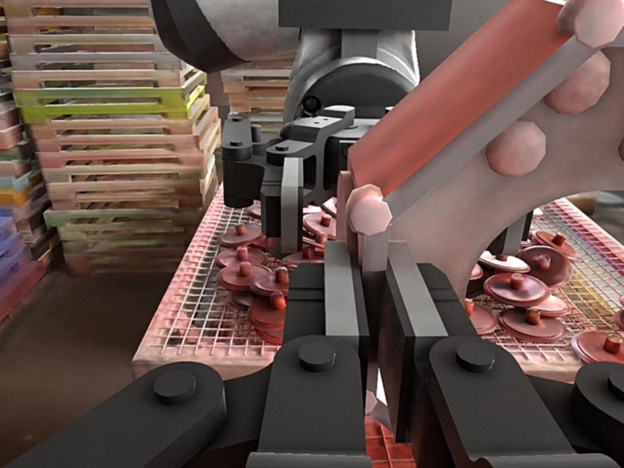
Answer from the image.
The estimated depth of the reddish-brown disc near (237, 235) from the camera is 69.8 centimetres.
For the spot at (476, 164) versus the pale pink mesh tray near (159, 346), closer to the camera is the spot at (476, 164).
Seen from the camera, the spot at (295, 100) lies at a depth of 30.2 centimetres.
Along the camera's viewing axis, the spot at (239, 197) is 19.4 centimetres out.
Measured from the camera, the closer of the spot at (470, 58) and the spot at (573, 442) is the spot at (573, 442).
